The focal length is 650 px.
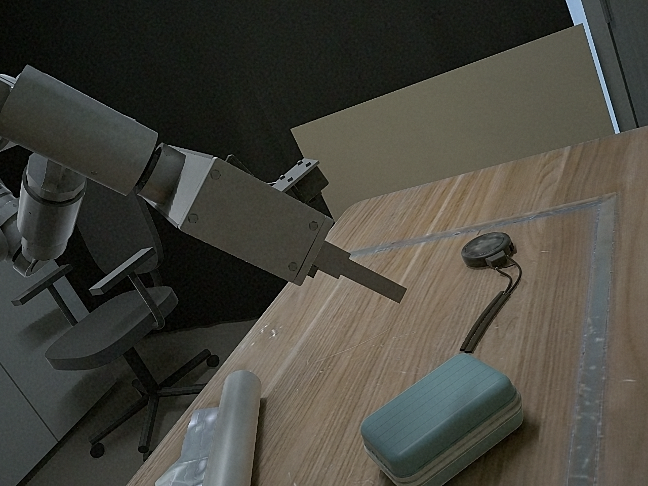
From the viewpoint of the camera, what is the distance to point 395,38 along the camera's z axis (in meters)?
2.200

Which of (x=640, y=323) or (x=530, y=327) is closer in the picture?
(x=640, y=323)

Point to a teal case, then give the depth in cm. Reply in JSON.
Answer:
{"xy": [477, 444], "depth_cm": 49.5}

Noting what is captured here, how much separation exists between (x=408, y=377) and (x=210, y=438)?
221mm

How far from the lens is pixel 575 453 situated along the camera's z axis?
1.544 feet

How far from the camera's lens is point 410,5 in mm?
2099

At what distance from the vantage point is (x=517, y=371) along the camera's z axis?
0.578 meters

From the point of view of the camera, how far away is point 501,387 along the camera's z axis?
49.9 centimetres

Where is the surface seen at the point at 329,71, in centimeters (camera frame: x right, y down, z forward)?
(1.9, -61.7, 233.9)

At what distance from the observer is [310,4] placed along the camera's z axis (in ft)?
7.358

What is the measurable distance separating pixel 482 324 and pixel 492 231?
0.218 m

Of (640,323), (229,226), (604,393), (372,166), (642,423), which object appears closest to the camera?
(229,226)

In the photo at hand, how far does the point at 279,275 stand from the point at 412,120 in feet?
6.561

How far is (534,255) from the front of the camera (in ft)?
2.447

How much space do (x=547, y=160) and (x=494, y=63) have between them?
120.8cm

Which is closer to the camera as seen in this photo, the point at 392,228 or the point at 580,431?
the point at 580,431

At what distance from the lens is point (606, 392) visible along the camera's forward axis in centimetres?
51.0

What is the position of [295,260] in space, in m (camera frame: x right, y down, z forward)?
(-0.016, 0.010, 0.365)

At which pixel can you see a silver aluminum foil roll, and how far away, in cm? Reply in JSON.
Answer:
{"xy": [228, 424], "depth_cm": 62.8}
